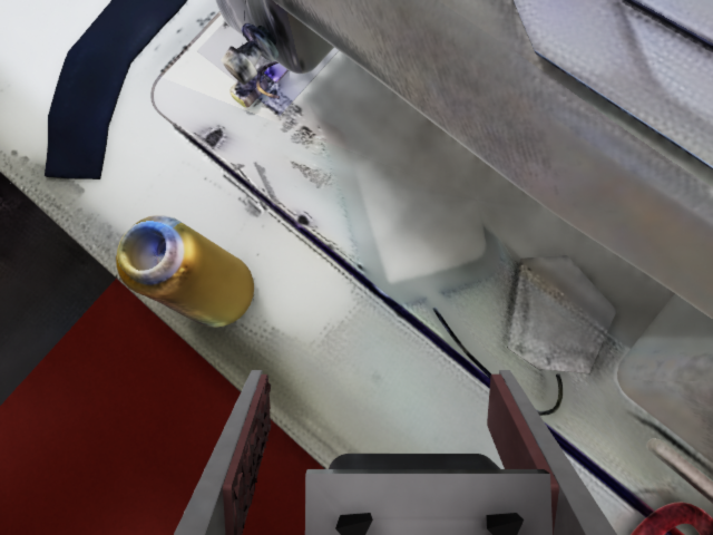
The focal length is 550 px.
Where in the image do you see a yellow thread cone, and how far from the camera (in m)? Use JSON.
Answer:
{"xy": [155, 273], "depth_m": 0.250}

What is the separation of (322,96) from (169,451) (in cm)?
56.4

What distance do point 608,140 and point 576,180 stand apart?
2.7 cm

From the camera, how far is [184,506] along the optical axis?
2.375ft

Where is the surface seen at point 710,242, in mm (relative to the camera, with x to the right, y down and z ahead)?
(104, -7, 160)

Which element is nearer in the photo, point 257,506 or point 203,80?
point 203,80

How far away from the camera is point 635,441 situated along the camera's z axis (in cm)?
32.1

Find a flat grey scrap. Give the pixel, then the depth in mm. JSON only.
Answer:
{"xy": [547, 303], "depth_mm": 336}

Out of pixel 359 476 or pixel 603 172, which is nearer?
pixel 359 476

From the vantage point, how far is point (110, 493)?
73.4 centimetres

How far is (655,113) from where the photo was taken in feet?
0.466

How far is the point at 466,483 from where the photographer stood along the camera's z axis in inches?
2.37

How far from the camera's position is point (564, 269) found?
1.113ft

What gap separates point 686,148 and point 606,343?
22.0 centimetres

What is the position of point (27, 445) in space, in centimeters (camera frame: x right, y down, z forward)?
(-45.6, 24.6, 75.5)

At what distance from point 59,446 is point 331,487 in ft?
2.731

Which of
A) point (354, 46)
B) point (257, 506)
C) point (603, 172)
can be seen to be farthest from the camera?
point (257, 506)

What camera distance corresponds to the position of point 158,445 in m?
0.742

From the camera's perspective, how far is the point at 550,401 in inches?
12.96
